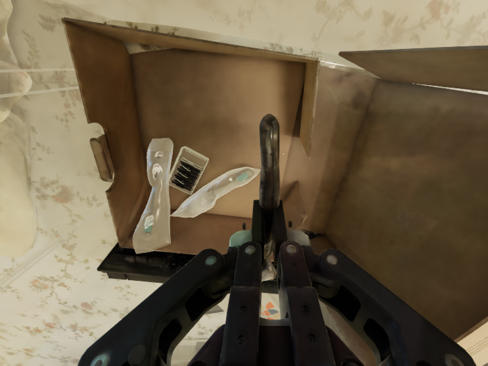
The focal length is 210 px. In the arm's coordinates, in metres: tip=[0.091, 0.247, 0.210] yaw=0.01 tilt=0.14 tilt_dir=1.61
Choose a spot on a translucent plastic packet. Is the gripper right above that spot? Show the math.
Translucent plastic packet: pixel (238, 177)
Where the gripper would land: (264, 136)
Error right in the image ≈ -0.042 m
Error up in the image ≈ -0.061 m
Image right, in the arm's axes = (cos(yaw), sin(yaw)) = (cos(0.01), sin(0.01)) = (1.000, 0.010)
Image up, in the arm's axes = (-sin(yaw), cos(yaw)) = (-0.010, 1.000)
Move = error right × image right + error up × image up = -0.042 × (1.000, 0.010) + (-0.061) × (-0.010, 1.000) = (-0.041, -0.061) m
New position = tip + move = (0.091, 0.247) + (-0.041, -0.061) = (0.050, 0.186) m
Distance to move = √((-0.041)² + (-0.061)²) = 0.073 m
Lined up (within 0.02 m)? 0.073 ≥ 0.02, so no
